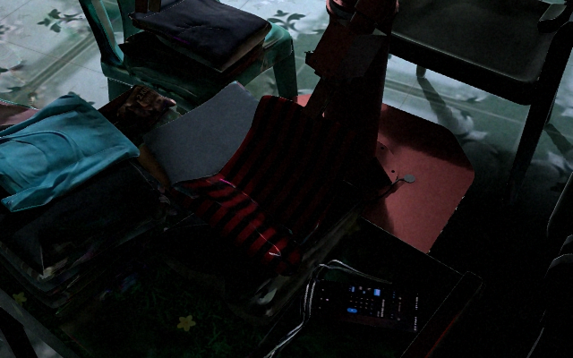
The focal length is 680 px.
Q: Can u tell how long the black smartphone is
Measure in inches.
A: Approximately 6.6 in.
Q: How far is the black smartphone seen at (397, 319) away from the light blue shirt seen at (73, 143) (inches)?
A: It comes to 22.7 in.
